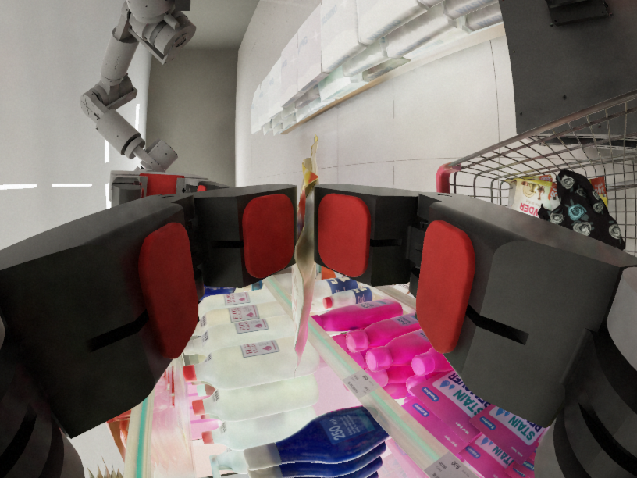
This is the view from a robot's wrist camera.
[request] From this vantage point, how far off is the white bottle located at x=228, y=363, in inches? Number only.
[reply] 18.5
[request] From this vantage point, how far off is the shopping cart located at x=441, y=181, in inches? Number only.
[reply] 22.3
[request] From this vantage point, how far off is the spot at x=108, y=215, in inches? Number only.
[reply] 2.8
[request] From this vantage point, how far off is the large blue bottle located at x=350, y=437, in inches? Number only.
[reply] 11.8
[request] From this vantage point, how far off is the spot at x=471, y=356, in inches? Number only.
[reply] 2.4
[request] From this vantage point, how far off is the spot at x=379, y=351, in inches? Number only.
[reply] 21.2
